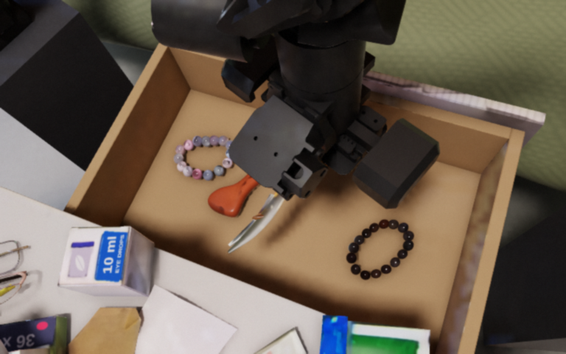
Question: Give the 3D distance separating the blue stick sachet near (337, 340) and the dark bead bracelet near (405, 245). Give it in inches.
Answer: 7.3

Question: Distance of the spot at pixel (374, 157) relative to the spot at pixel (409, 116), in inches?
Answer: 6.8

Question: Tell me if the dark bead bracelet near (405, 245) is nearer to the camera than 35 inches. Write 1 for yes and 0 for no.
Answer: 1

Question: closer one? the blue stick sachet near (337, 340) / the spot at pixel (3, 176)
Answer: blue stick sachet near (337, 340)

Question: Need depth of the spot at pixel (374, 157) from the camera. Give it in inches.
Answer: 13.1

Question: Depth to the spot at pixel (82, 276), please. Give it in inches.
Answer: 13.5

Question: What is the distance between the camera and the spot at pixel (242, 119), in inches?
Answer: 23.7

